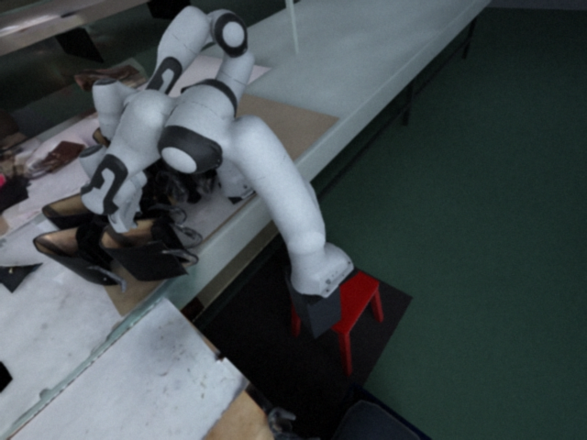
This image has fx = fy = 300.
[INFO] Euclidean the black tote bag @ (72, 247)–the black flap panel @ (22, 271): 32 centimeters.
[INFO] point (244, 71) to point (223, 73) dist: 7 centimeters.
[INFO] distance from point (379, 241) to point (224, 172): 121 centimeters.
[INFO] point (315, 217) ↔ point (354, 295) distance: 73 centimeters.
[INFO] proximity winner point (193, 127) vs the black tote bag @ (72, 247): Point (193, 127).
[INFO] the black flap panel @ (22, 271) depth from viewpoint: 123 centimeters.
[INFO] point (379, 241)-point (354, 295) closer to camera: Point (354, 295).
